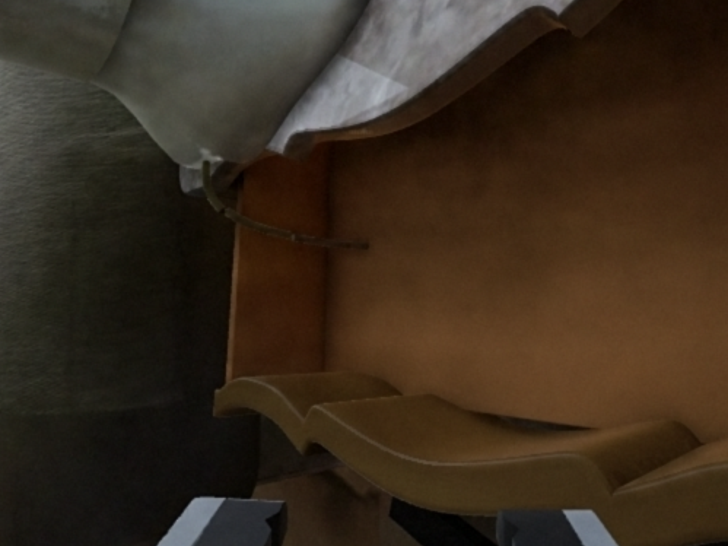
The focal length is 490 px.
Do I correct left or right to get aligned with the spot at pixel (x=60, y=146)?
left
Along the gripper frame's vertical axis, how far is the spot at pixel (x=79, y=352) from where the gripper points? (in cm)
4.0 centimeters down
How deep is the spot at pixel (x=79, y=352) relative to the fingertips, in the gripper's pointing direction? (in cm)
29.5 centimeters
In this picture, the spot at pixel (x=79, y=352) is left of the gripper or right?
left
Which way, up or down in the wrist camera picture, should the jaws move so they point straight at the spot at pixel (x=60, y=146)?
up
